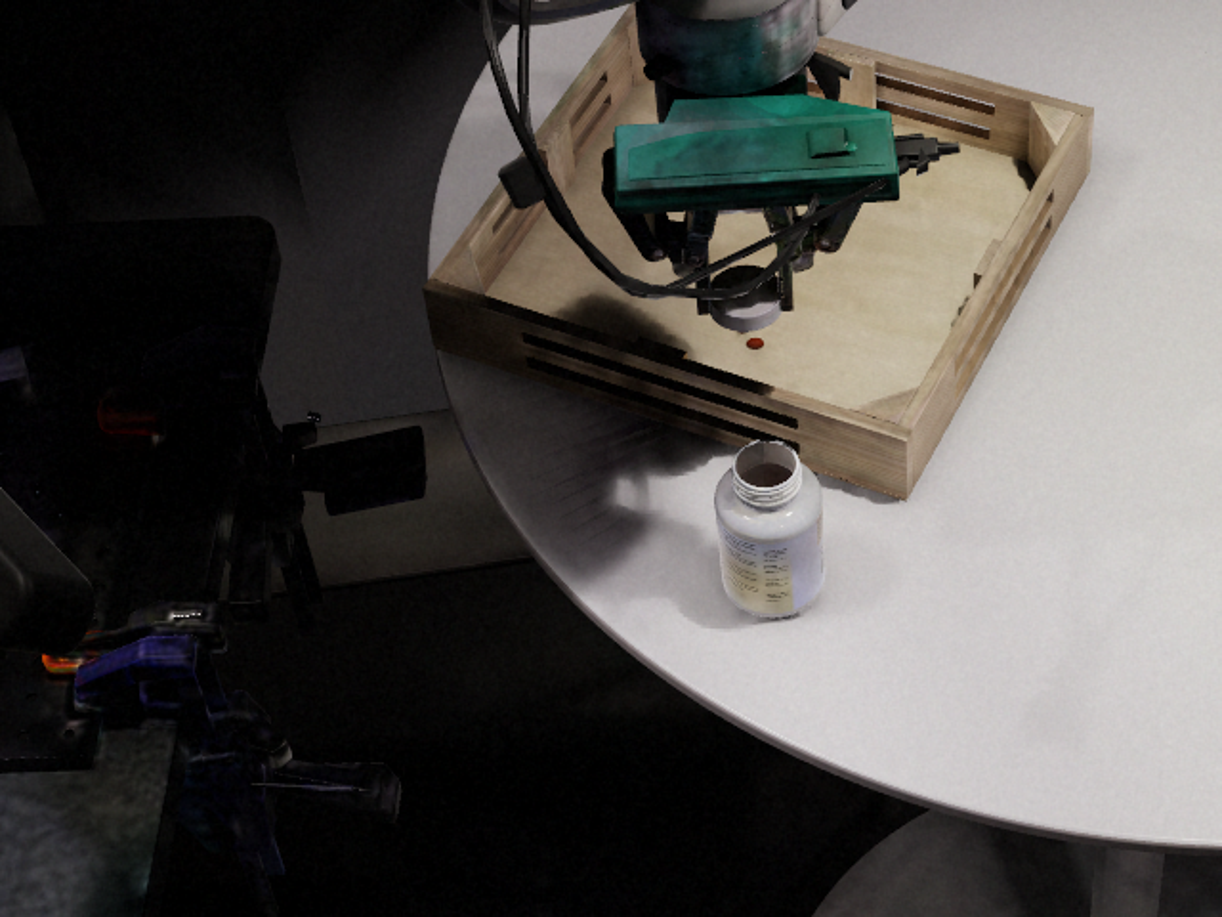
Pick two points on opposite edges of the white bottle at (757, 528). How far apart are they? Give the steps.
Actual size ≈ 5.4 cm
Edge pixels: (718, 530), (822, 526)
Size in pixels = √((822 - 718)² + (530 - 526)²) = 104 px
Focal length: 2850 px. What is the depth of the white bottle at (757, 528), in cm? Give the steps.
Distance from the camera = focal length × actual size / size in pixels = 2850 × 5.4 / 104 = 148.0 cm
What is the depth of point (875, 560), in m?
1.537
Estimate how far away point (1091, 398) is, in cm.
159.9
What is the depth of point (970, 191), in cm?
171.0
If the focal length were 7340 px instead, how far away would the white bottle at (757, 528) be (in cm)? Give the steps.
Distance from the camera = focal length × actual size / size in pixels = 7340 × 5.4 / 104 = 381.1 cm
